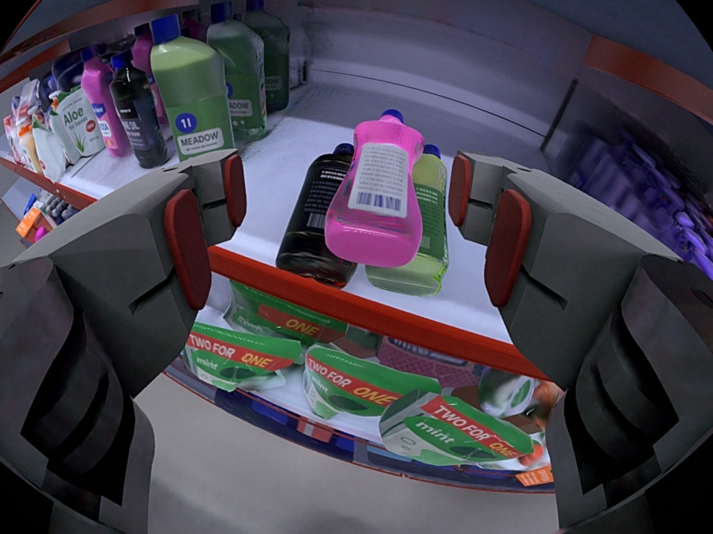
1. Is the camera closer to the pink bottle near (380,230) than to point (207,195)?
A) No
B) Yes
A
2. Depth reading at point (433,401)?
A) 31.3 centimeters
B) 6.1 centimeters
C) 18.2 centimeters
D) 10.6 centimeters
A
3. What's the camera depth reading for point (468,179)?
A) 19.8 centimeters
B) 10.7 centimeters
B
